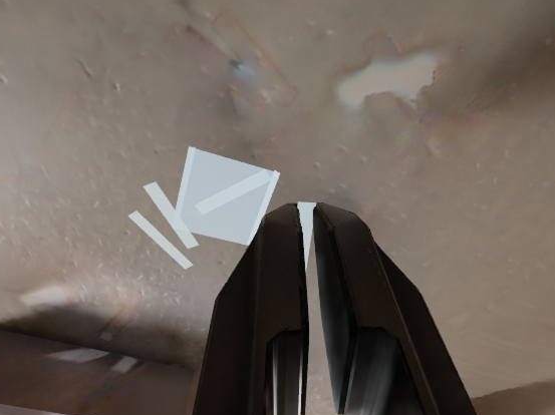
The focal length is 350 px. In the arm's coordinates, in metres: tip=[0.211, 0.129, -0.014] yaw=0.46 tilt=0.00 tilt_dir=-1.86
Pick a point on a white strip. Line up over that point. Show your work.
White strip: at (149, 229)
Going straight down, the gripper lands at: (299, 162)
Offset right in the image ≈ -0.059 m
Offset up in the image ≈ -0.027 m
Image right, in the arm's axes = (cos(yaw), sin(yaw)) = (cos(0.46), sin(0.46)) = (0.896, 0.444)
Image up, in the arm's axes = (-sin(yaw), cos(yaw)) = (-0.444, 0.896)
Move = offset right × image right + offset up × image up = -0.059 × (0.896, 0.444) + (-0.027) × (-0.444, 0.896) = (-0.041, -0.050) m
New position = tip + move = (0.211, 0.129) + (-0.041, -0.050) = (0.170, 0.079) m
Length of the move = √((-0.041)² + (-0.050)²) = 0.065 m
Lined up to begin with (within 0.02 m)? 0.065 ≥ 0.02, so no
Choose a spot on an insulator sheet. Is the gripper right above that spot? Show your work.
Insulator sheet: at (228, 214)
Going straight down, the gripper lands at: (299, 162)
Offset right in the image ≈ -0.027 m
Offset up in the image ≈ -0.019 m
Image right, in the arm's axes = (cos(yaw), sin(yaw)) = (cos(0.46), sin(0.46)) = (0.896, 0.444)
Image up, in the arm's axes = (-sin(yaw), cos(yaw)) = (-0.444, 0.896)
Move = offset right × image right + offset up × image up = -0.027 × (0.896, 0.444) + (-0.019) × (-0.444, 0.896) = (-0.016, -0.029) m
New position = tip + move = (0.211, 0.129) + (-0.016, -0.029) = (0.195, 0.100) m
Length of the move = √((-0.016)² + (-0.029)²) = 0.033 m
Lined up (within 0.02 m)? 0.033 ≥ 0.02, so no
